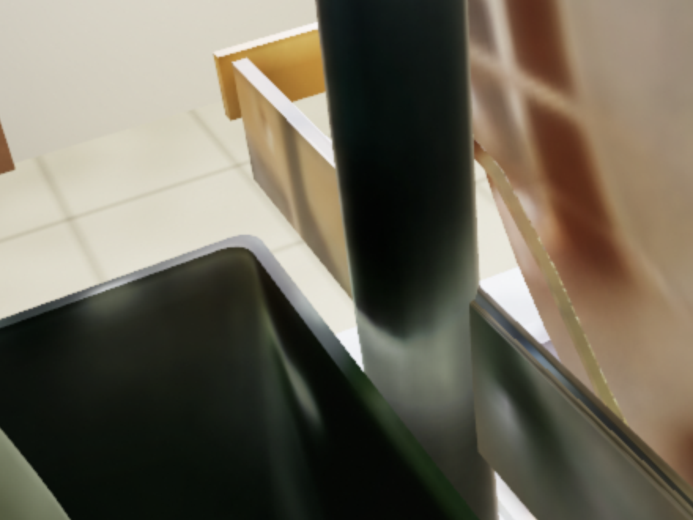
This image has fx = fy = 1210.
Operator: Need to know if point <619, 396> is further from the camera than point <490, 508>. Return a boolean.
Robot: true
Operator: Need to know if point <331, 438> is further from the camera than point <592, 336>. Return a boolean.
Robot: false
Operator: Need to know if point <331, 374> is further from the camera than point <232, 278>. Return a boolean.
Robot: false
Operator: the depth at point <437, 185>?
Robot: 111 mm
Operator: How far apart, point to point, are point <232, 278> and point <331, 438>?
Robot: 25 mm
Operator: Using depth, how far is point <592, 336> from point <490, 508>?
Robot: 55 mm
